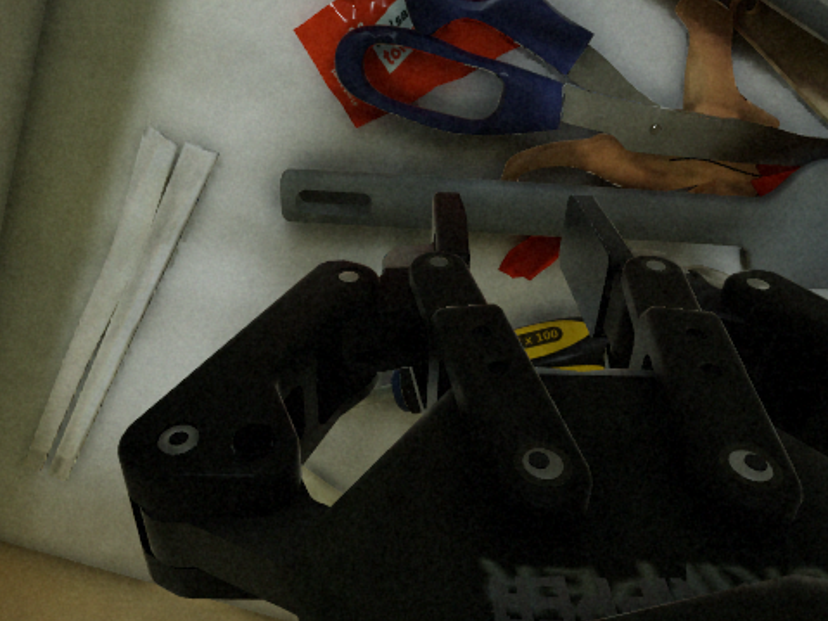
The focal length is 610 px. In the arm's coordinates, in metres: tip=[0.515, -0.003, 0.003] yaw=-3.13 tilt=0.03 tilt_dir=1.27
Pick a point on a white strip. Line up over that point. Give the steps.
White strip: pixel (102, 367)
Going straight down, the gripper lands at: (484, 144)
Gap right in the image ≈ -0.164 m
Gap up in the image ≈ -0.109 m
Image right, in the arm's axes = (cos(yaw), sin(yaw)) = (cos(-3.13), sin(-3.13)) = (-1.000, -0.012)
Image up, in the arm's axes = (-sin(yaw), cos(yaw)) = (0.012, -1.000)
Move = gap right × image right + gap up × image up = -0.164 × (-1.000, -0.012) + (-0.109) × (0.012, -1.000) = (0.163, 0.111) m
New position = tip + move = (0.515, -0.003) + (0.163, 0.111) = (0.678, 0.108) m
Distance to move = √(0.163² + 0.111²) = 0.197 m
Lined up before the move (within 0.02 m)? 0.197 ≥ 0.02, so no
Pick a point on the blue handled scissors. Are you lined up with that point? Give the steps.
Blue handled scissors: pixel (543, 113)
Going straight down, the gripper lands at: (484, 144)
Gap right in the image ≈ 0.017 m
Gap up in the image ≈ 0.017 m
Image right, in the arm's axes = (cos(yaw), sin(yaw)) = (cos(-3.13), sin(-3.13)) = (-1.000, -0.012)
Image up, in the arm's axes = (-sin(yaw), cos(yaw)) = (0.012, -1.000)
Move = gap right × image right + gap up × image up = 0.017 × (-1.000, -0.012) + 0.017 × (0.012, -1.000) = (-0.017, -0.017) m
New position = tip + move = (0.515, -0.003) + (-0.017, -0.017) = (0.498, -0.020) m
Distance to move = √((-0.017)² + (-0.017)²) = 0.024 m
Lined up (within 0.02 m)? 0.024 ≥ 0.02, so no
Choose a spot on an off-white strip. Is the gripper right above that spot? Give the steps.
Off-white strip: pixel (140, 192)
Going straight down, the gripper lands at: (484, 144)
Gap right in the image ≈ -0.131 m
Gap up in the image ≈ -0.021 m
Image right, in the arm's axes = (cos(yaw), sin(yaw)) = (cos(-3.13), sin(-3.13)) = (-1.000, -0.012)
Image up, in the arm's axes = (-sin(yaw), cos(yaw)) = (0.012, -1.000)
Move = gap right × image right + gap up × image up = -0.131 × (-1.000, -0.012) + (-0.021) × (0.012, -1.000) = (0.131, 0.023) m
New position = tip + move = (0.515, -0.003) + (0.131, 0.023) = (0.646, 0.020) m
Distance to move = √(0.131² + 0.023²) = 0.133 m
Lined up (within 0.02 m)? 0.133 ≥ 0.02, so no
